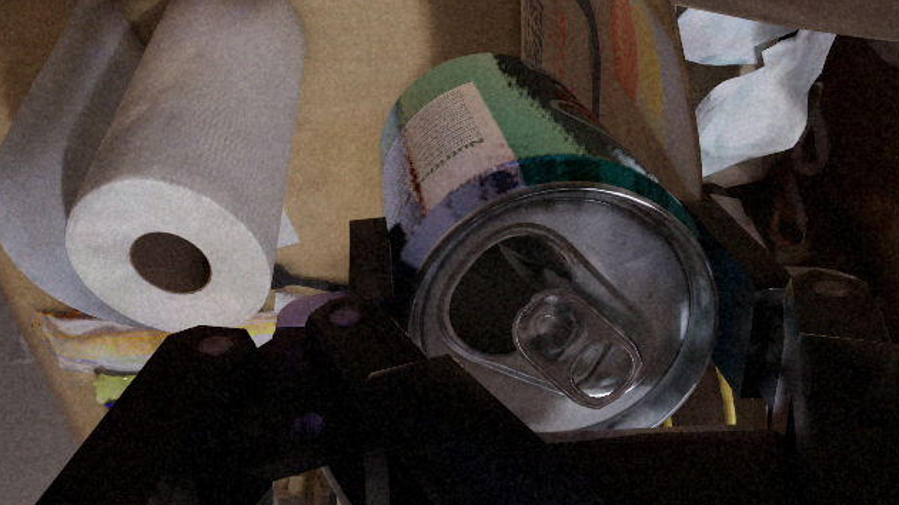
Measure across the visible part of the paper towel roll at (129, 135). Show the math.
Real size: about 15.6 cm
Edges: (20, 107), (286, 175)
Size in pixels = sqrt((286 - 20)^2 + (175 - 107)^2) = 275 px
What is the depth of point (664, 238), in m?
0.14
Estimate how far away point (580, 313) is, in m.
0.14
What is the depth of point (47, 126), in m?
0.52
